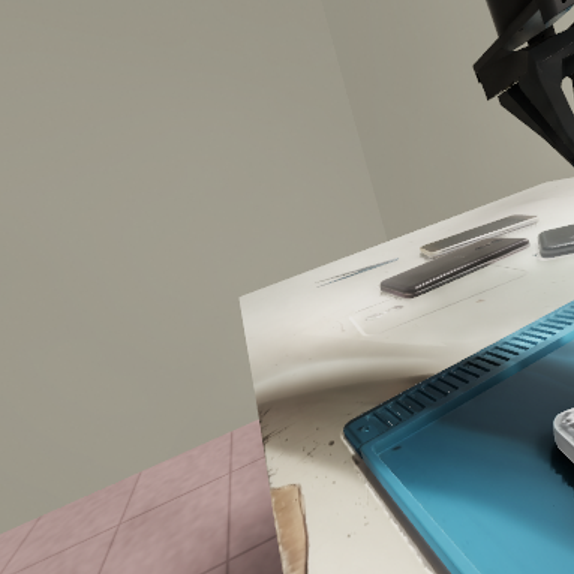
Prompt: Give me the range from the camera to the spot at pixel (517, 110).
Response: Approx. 25.2 centimetres

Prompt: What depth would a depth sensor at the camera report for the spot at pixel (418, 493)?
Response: Approx. 10.4 centimetres

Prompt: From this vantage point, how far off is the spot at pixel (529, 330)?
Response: Approx. 17.4 centimetres

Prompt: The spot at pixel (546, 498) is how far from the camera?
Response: Approx. 8.2 centimetres

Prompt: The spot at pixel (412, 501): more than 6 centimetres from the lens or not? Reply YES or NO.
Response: YES

